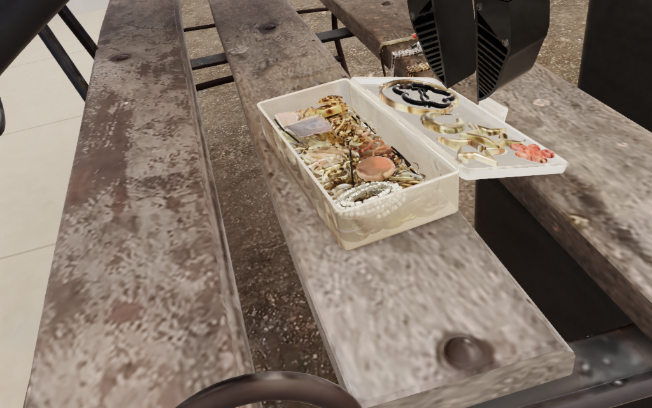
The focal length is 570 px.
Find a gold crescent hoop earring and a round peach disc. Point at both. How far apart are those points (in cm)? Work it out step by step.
Gold crescent hoop earring: pixel (460, 125), depth: about 35.5 cm
Round peach disc: pixel (384, 169), depth: about 32.8 cm
Offset in the image plane: about 5.8 cm
Depth offset = 35.5 - 32.8 = 2.7 cm
Total distance = sqrt(offset in the image plane^2 + depth offset^2) = sqrt(5.8^2 + 2.7^2) = 6.4 cm
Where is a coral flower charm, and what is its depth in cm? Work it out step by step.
Location: (536, 155)
Opposite edges: (509, 146), (553, 157)
Apparent size = sqrt((553 - 509)^2 + (157 - 146)^2) = 45 px
Real size: about 2.6 cm
Distance = focal length * real size / apparent size = 570 * 2.6 / 45 = 32.9 cm
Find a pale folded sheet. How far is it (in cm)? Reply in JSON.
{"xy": [308, 122], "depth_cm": 37.9}
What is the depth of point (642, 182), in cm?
31.4
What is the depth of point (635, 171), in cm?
32.3
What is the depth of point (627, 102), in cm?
54.0
